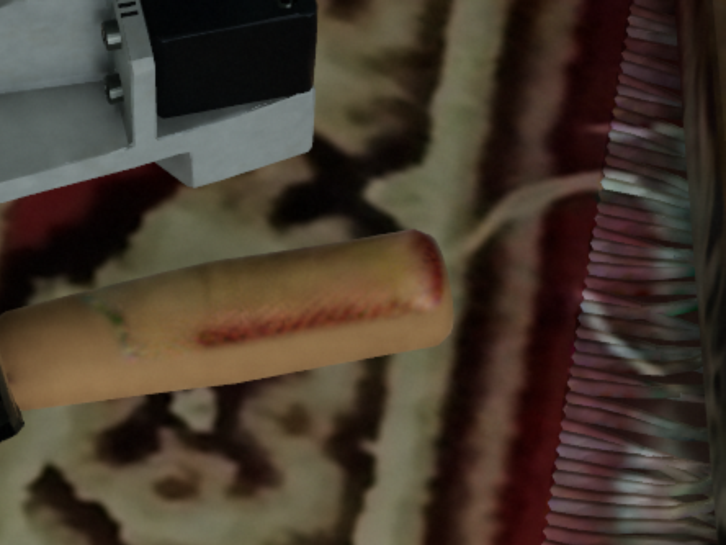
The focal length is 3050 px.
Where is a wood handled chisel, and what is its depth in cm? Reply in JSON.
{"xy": [370, 288], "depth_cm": 62.7}
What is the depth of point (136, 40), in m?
0.518
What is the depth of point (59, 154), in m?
0.534
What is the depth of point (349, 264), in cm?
62.9
